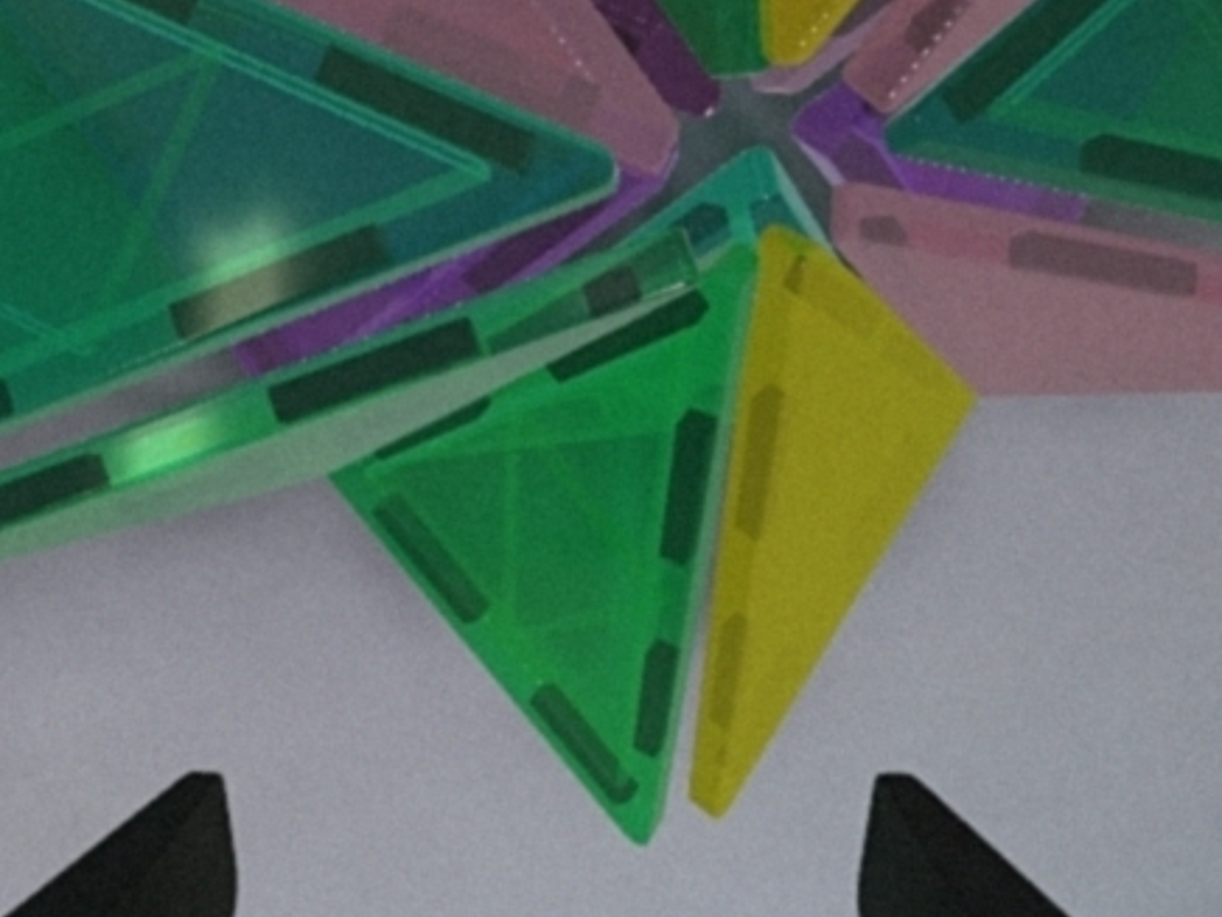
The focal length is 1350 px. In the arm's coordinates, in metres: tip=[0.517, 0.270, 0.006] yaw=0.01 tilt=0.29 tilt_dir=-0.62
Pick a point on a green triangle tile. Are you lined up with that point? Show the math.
Green triangle tile: at (589, 466)
Going straight down, the gripper lands at: (454, 454)
Gap right in the image ≈ 0.013 m
Gap up in the image ≈ 0.006 m
Image right, in the arm's axes = (cos(yaw), sin(yaw)) = (cos(0.01), sin(0.01)) = (1.000, 0.010)
Image up, in the arm's axes = (-sin(yaw), cos(yaw)) = (-0.010, 1.000)
Move = gap right * image right + gap up * image up = 0.013 * (1.000, 0.010) + 0.006 * (-0.010, 1.000) = (0.013, 0.006) m
New position = tip + move = (0.517, 0.270) + (0.013, 0.006) = (0.530, 0.276) m
Distance to move = sqrt(0.013^2 + 0.006^2) = 0.014 m
Lined up (within 0.02 m)? 0.014 < 0.02, so yes
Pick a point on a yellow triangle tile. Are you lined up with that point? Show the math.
Yellow triangle tile: at (878, 436)
Going straight down, the gripper lands at: (454, 454)
Gap right in the image ≈ 0.051 m
Gap up in the image ≈ -0.004 m
Image right, in the arm's axes = (cos(yaw), sin(yaw)) = (cos(0.01), sin(0.01)) = (1.000, 0.010)
Image up, in the arm's axes = (-sin(yaw), cos(yaw)) = (-0.010, 1.000)
Move = gap right * image right + gap up * image up = 0.051 * (1.000, 0.010) + (-0.004) * (-0.010, 1.000) = (0.051, -0.003) m
New position = tip + move = (0.517, 0.270) + (0.051, -0.003) = (0.568, 0.267) m
Distance to move = sqrt(0.051^2 + (-0.003)^2) = 0.051 m
Lined up (within 0.02 m)? 0.051 >= 0.02, so no
